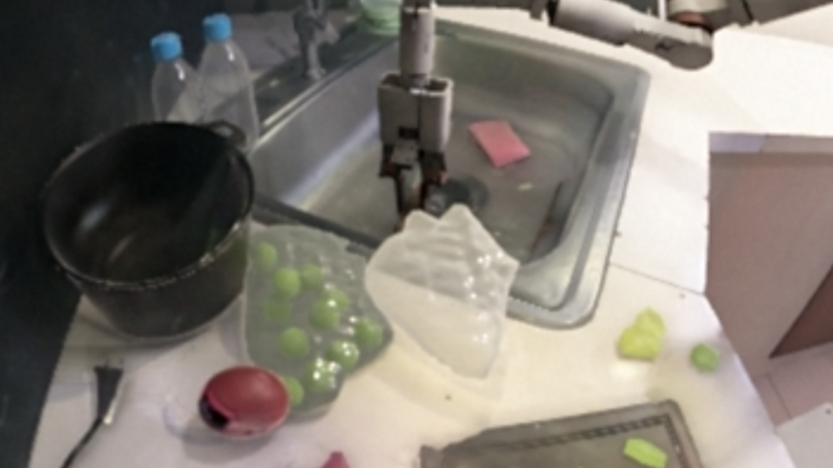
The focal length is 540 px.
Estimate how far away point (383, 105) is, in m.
0.629
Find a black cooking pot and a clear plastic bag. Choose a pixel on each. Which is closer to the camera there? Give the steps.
Black cooking pot: pixel (186, 219), depth: about 51.7 cm
Clear plastic bag: pixel (459, 312), depth: about 40.3 cm
Compare the depths: 40.3 < 51.7
Closer: clear plastic bag
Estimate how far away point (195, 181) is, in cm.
50.0
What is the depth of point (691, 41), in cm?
59.5
